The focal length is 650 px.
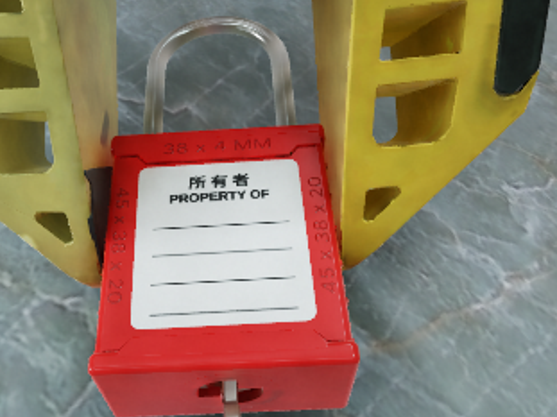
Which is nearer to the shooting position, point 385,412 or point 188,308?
point 188,308

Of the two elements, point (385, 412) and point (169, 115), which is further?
point (169, 115)

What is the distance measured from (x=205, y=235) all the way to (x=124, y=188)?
17 millimetres

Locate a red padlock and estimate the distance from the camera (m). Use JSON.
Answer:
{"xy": [251, 249], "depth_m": 0.100}

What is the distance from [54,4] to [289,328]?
5.5cm

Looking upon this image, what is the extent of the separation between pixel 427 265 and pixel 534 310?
23 mm

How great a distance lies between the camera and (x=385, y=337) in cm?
13.3

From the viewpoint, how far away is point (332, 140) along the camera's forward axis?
0.11 m

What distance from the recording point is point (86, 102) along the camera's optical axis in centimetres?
10.0

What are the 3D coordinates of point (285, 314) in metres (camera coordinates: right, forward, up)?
(0.001, 0.094, -0.015)

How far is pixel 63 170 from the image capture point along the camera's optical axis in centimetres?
9.4

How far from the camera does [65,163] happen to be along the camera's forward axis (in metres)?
0.09

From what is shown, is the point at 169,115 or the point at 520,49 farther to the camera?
the point at 169,115

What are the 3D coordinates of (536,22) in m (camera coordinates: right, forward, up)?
(0.034, 0.091, 0.025)

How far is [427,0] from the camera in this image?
89 mm

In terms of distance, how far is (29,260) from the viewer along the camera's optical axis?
0.14 metres

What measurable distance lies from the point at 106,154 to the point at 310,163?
3.6cm

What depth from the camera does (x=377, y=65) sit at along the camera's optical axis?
92 mm
